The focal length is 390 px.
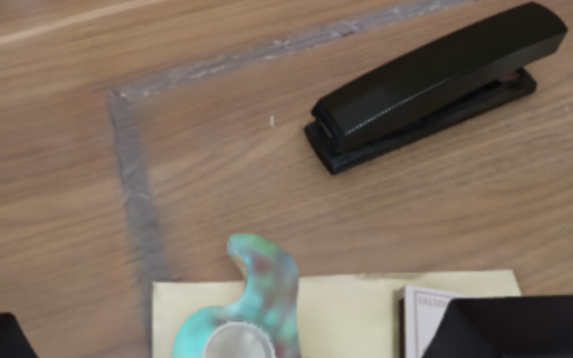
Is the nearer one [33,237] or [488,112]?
[33,237]

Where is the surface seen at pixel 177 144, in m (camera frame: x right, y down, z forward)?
(-0.076, -0.024, 0.260)

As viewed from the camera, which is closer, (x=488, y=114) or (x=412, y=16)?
(x=488, y=114)

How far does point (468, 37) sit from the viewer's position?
24.1 centimetres

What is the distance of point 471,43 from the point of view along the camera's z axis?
9.41 inches

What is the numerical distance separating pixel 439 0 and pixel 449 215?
7.59 inches

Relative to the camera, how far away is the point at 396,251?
0.233 metres

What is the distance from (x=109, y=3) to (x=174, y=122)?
5.92 inches

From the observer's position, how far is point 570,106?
0.952 feet

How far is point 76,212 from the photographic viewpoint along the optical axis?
23.2 centimetres

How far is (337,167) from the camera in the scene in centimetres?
24.7

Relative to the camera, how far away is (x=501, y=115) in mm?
284

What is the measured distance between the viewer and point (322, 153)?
25.1cm

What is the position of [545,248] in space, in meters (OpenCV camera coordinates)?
(0.139, 0.038, 0.240)

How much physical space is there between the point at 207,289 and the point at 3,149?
17.9cm

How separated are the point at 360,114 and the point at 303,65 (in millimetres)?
92

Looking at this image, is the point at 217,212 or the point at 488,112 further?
the point at 488,112
